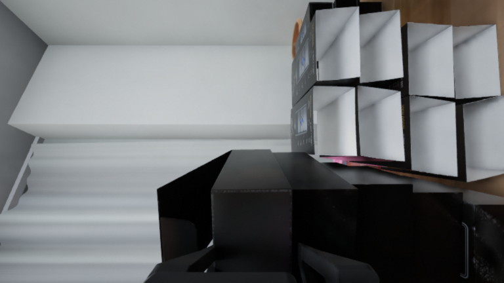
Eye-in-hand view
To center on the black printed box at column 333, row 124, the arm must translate right.
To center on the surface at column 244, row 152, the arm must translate left.
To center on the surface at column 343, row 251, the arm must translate right.
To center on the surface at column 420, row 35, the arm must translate right.
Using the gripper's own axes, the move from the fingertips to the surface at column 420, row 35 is 24.6 cm right, 24.1 cm up and 15.4 cm forward.
